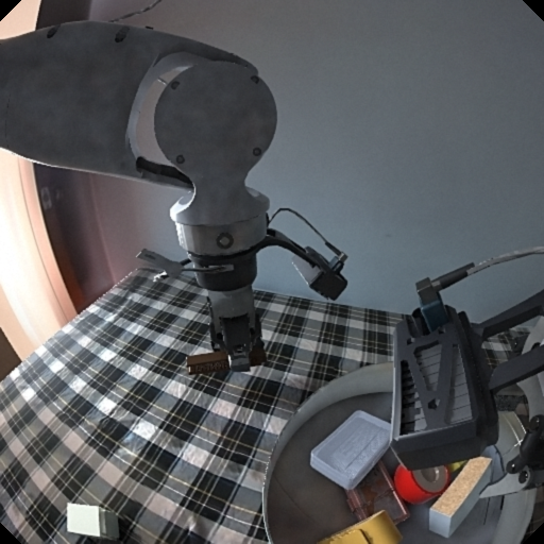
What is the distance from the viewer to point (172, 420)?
0.242 m

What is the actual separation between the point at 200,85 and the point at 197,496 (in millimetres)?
322

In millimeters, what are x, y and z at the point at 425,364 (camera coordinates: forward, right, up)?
(81, 59, -36)

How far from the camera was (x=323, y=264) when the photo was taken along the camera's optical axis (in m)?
0.252

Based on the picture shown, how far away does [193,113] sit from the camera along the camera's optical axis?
11.9 cm

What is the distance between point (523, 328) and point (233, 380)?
0.577m

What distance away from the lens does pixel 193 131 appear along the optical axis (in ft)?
0.409

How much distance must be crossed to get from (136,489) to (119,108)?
316 millimetres

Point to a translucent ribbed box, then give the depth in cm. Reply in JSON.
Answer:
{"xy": [366, 434], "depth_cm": 19.8}

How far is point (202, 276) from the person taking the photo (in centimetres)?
20.6

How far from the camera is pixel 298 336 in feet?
1.228

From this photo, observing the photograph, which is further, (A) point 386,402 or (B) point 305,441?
(A) point 386,402

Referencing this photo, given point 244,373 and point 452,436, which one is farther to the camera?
point 244,373

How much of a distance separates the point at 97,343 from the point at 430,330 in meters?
0.438

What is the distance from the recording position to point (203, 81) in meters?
0.112

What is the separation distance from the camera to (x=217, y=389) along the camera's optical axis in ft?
0.941

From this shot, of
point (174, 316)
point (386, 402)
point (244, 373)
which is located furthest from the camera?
point (174, 316)

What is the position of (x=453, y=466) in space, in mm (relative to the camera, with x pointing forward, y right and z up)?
(152, 178, -192)
